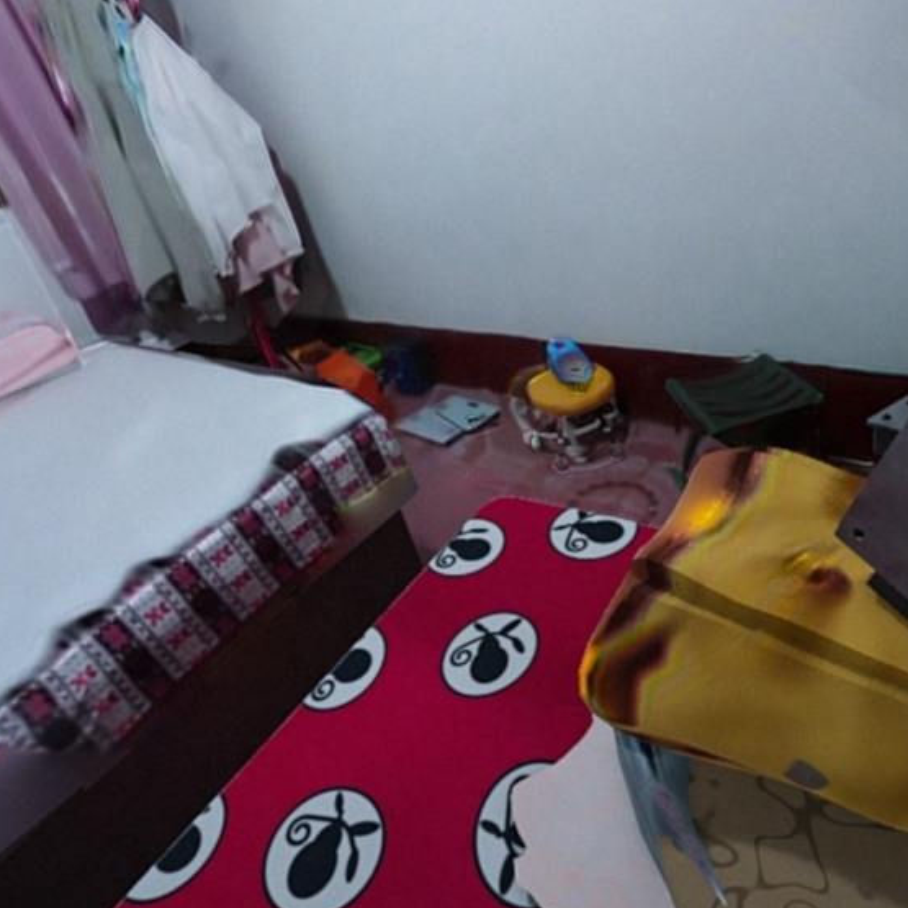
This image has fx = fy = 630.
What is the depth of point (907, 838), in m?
0.389
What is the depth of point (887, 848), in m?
0.387
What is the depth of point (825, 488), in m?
0.390
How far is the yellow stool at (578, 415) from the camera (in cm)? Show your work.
Physical span: about 24.8 cm
Edges: (535, 426), (614, 407)
Span in the image = sqrt((614 - 535)^2 + (426 - 407)^2) = 81 px
Depth = focal length * physical span / span in the image = 630 * 24.8 / 81 = 192.9 cm
